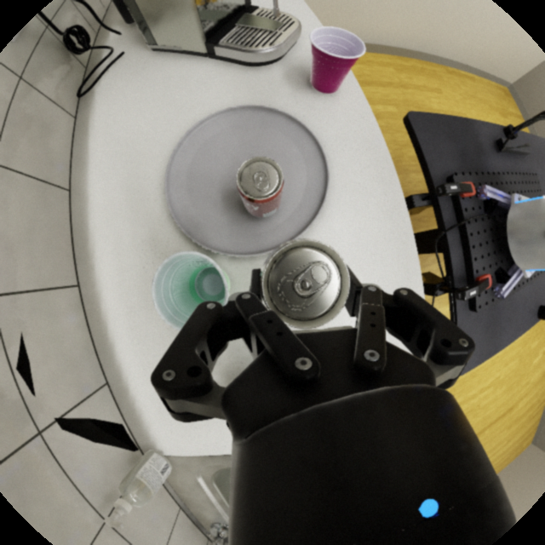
Input: Given the clear soap bottle at (137, 487) and the white soda can at (313, 280), return the one farther from the camera.
Output: The clear soap bottle
Input: Which is closer: pixel (215, 375), the drink can at (259, 192)?
Output: The drink can at (259, 192)
Input: Quick one: depth of pixel (359, 404)?
Output: 4.2cm
Input: Between the magenta plastic cup at (324, 69) and the white soda can at (313, 280), how far is it?
Output: 37.1cm
Input: Say the depth of the magenta plastic cup at (324, 69).
Output: 28.8cm
Input: how far is it pixel (359, 404) to pixel (65, 401)
Output: 44.7cm
Input: Distance of pixel (234, 272) from the lens?
Output: 36.8cm
